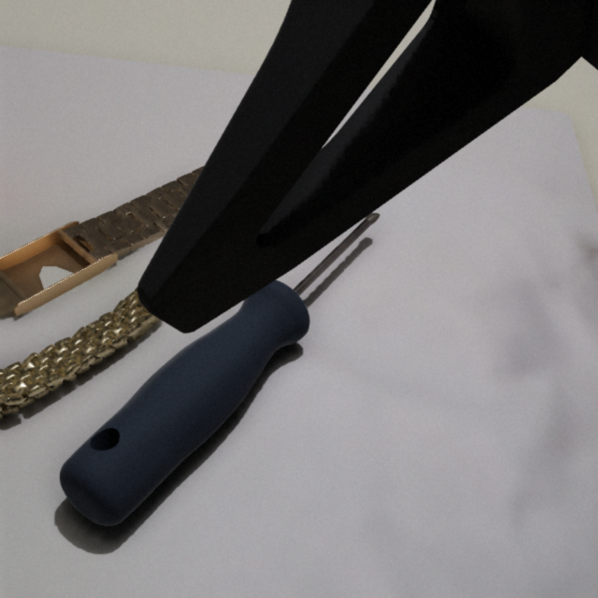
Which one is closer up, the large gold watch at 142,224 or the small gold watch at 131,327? the small gold watch
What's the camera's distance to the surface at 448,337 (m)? 0.298 meters
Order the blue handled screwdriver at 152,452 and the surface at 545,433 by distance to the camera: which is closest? the blue handled screwdriver at 152,452
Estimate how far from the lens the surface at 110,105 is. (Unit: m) 0.395 meters
